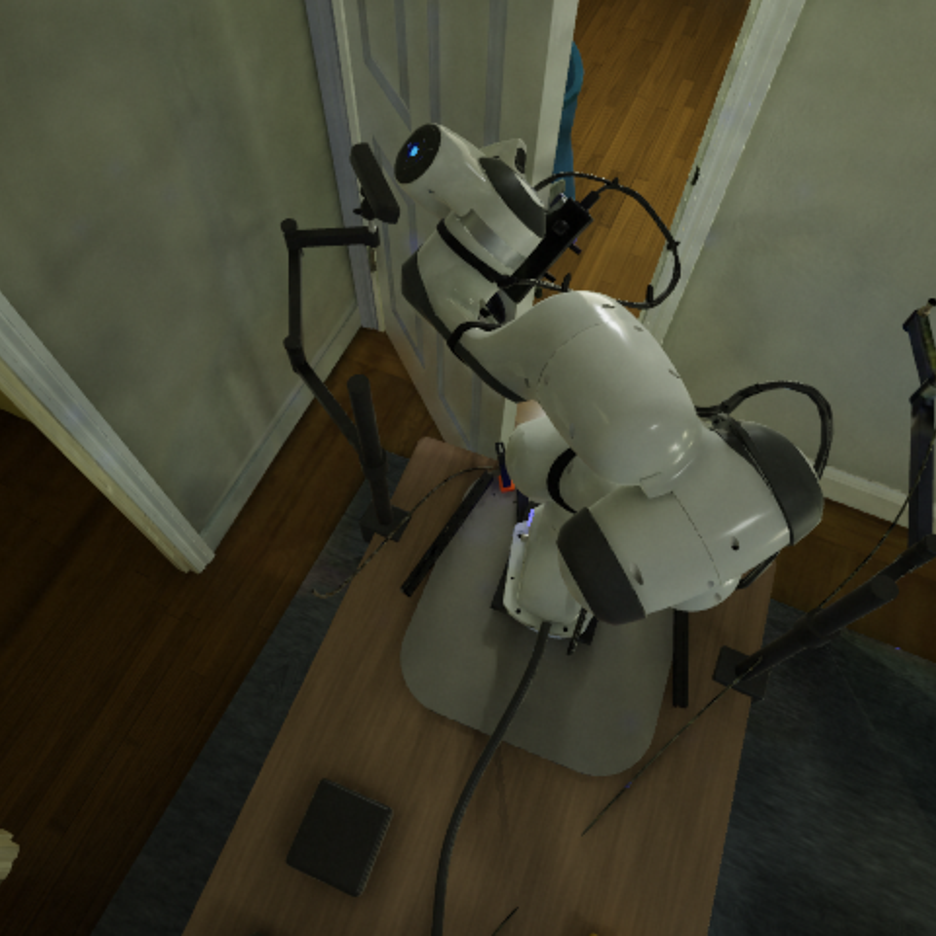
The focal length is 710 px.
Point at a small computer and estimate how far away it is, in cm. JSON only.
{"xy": [342, 825], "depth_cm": 99.7}
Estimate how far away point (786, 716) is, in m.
1.825
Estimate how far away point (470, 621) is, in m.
1.181
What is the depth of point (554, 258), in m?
0.855
